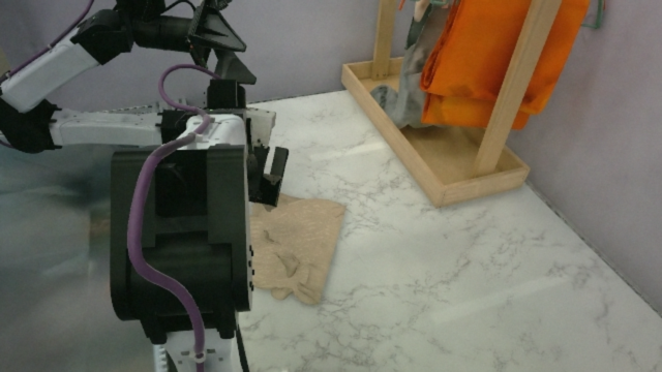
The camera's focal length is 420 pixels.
Prompt: Less than 2 m between the lens and the wooden clothes rack at x=442, y=158? Yes or no?
Response: yes

Prompt: Looking at this photo, would you say point x=95, y=301 is nearer to the camera than point x=373, y=148? Yes or no?
Response: yes

Prompt: How far into the scene is point x=639, y=183, counting from the camera? Tell me briefly.
Response: Maybe 0.772 m.

Prompt: What is the depth value of point x=277, y=89? Tell me briefly.
Response: Around 1.261 m.

Prompt: I need to know which is nearer the camera, point x=143, y=128 or point x=191, y=293. Tell me briefly.
Response: That would be point x=191, y=293.

Prompt: What's the camera depth reading for point x=134, y=78? Tell me briefly.
Response: Roughly 1.090 m from the viewpoint.

